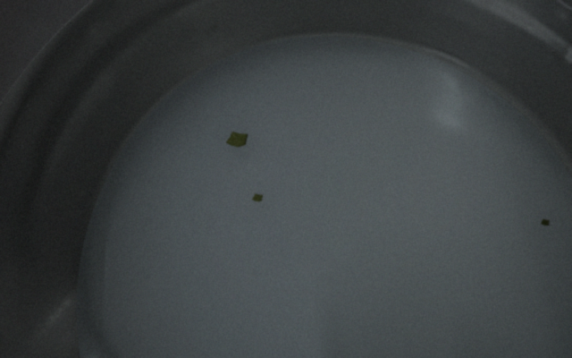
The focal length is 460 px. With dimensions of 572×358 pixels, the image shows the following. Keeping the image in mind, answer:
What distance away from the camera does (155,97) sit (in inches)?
8.45

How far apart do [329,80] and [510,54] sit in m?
0.08

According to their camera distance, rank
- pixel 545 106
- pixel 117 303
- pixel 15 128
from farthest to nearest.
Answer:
pixel 545 106 > pixel 117 303 > pixel 15 128

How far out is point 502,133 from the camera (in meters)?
0.21

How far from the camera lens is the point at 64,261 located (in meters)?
0.18

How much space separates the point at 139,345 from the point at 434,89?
0.557 feet

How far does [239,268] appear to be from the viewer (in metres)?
0.18

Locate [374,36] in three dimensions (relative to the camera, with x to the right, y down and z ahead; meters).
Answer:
(0.044, -0.070, 0.226)

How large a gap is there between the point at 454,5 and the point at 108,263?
183 millimetres

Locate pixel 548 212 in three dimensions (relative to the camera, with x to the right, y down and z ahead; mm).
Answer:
(113, 14, 198)

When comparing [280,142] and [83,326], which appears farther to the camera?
[280,142]

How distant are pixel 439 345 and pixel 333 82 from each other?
0.405 ft

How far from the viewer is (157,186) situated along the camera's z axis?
20.1 cm

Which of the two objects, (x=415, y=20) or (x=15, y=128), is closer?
(x=15, y=128)

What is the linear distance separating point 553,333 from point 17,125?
0.699 ft

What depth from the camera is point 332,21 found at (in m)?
0.22

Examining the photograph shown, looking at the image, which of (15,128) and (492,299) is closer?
(15,128)

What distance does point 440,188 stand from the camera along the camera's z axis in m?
0.20

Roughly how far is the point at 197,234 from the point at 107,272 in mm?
38

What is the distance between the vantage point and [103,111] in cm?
19.2

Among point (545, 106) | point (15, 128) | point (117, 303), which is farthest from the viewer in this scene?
point (545, 106)

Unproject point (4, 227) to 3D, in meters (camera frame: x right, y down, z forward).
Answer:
(-0.094, 0.016, 0.154)

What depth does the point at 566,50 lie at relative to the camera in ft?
0.61
